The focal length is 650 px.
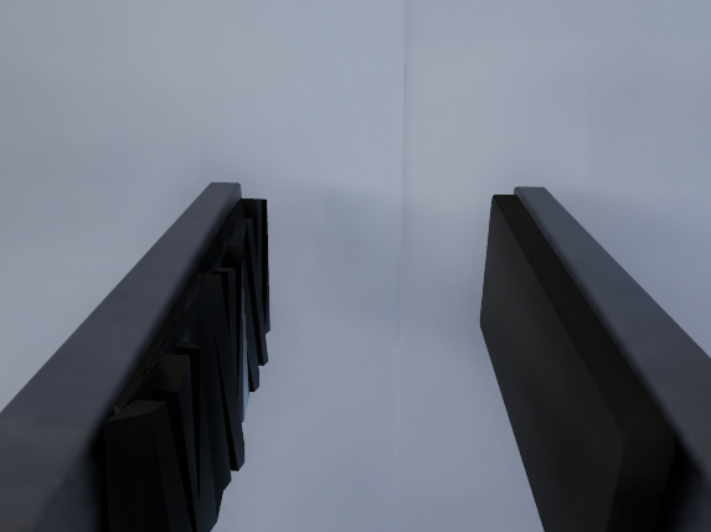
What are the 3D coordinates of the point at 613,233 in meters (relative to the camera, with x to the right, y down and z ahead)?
(0.042, -0.005, 0.105)

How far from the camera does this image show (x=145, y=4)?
10.3 centimetres

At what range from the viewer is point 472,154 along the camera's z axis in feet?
0.34

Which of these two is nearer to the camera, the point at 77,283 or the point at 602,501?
the point at 602,501

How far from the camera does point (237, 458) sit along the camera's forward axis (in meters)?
0.06

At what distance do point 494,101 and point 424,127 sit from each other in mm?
12

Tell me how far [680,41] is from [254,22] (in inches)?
2.67

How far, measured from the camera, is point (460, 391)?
10.7 centimetres

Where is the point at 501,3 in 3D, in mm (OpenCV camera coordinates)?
(23, -42, 103)

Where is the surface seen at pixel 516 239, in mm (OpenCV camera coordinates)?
(17, -3, 68)

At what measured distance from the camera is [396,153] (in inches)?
4.12

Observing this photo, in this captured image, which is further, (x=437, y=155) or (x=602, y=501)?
(x=437, y=155)

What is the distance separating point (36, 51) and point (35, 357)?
49 mm

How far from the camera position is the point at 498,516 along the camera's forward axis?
10.8 cm

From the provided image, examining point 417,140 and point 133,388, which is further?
point 417,140

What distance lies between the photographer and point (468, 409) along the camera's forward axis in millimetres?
107

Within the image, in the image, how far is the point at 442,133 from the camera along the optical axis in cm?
10.5

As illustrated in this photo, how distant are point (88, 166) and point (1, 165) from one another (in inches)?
0.54

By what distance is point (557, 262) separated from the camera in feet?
0.20

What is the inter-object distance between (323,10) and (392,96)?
0.056 feet
